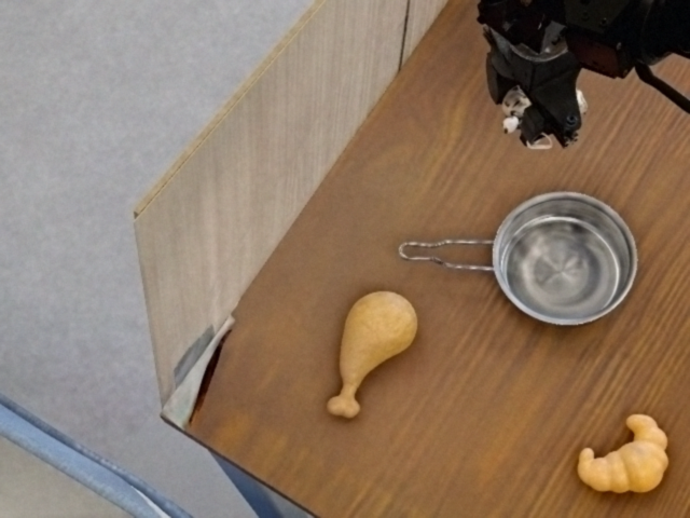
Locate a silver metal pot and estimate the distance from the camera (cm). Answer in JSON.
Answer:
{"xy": [564, 271], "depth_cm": 93.1}

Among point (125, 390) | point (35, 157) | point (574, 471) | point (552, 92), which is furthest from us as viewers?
point (35, 157)

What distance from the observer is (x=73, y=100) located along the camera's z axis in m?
1.84

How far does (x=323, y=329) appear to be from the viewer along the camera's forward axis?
931mm

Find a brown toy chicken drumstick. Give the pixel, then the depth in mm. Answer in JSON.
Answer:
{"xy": [370, 316], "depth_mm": 891}

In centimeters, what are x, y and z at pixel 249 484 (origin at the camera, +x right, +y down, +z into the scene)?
(-7.6, 18.0, 104.1)

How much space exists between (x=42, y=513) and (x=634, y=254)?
17.40 inches

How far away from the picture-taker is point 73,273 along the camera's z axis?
5.709 feet

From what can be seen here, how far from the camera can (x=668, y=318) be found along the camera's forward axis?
35.95 inches

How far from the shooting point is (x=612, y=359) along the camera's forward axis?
905 millimetres

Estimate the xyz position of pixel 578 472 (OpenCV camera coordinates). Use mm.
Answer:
(156, 142, 867)

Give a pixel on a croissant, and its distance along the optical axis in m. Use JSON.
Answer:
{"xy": [642, 458], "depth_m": 0.852}

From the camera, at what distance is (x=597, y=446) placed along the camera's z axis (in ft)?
2.90

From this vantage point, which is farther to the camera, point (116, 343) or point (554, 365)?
point (116, 343)

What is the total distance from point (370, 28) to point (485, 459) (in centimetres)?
30.6

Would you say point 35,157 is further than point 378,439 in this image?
Yes

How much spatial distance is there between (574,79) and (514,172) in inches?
6.00

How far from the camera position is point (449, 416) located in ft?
2.95

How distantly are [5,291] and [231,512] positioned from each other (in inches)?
17.06

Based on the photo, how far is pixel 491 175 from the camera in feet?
3.17
